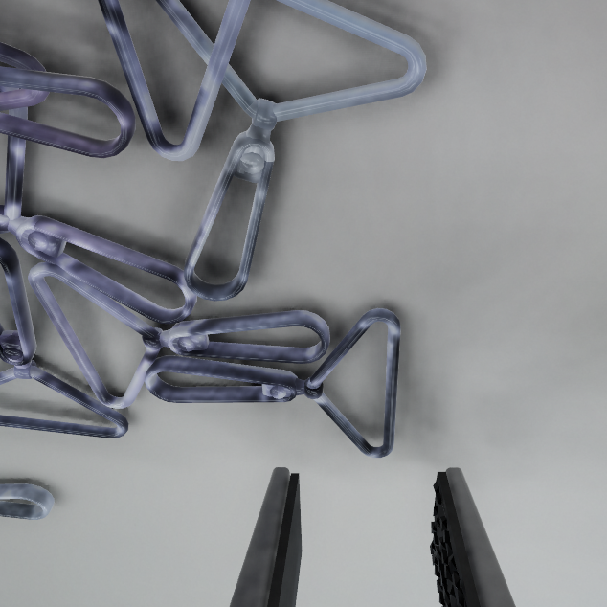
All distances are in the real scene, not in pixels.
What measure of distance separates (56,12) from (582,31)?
3.45 inches

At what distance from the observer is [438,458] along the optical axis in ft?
0.506

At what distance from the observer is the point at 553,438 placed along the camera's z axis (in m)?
0.144

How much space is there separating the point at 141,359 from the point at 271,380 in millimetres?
35

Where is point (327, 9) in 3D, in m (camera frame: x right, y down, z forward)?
(0.004, -0.045, 0.085)

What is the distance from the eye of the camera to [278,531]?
0.117m

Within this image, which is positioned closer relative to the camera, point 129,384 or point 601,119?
point 601,119

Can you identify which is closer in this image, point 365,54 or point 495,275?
point 365,54

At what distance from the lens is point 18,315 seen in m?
0.130

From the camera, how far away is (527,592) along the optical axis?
193 mm

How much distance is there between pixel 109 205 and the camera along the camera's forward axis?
0.119 meters

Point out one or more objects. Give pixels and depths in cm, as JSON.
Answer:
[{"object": "metal hook", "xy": [311, 388], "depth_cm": 13.7}]

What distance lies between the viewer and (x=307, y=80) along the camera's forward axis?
0.098 m

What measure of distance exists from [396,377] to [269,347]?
0.104ft

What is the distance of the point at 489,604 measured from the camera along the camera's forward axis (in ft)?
0.310

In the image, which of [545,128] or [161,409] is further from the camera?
[161,409]

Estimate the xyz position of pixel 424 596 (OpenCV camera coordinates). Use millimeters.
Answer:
(46, 110, 202)

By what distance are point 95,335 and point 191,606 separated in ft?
0.464
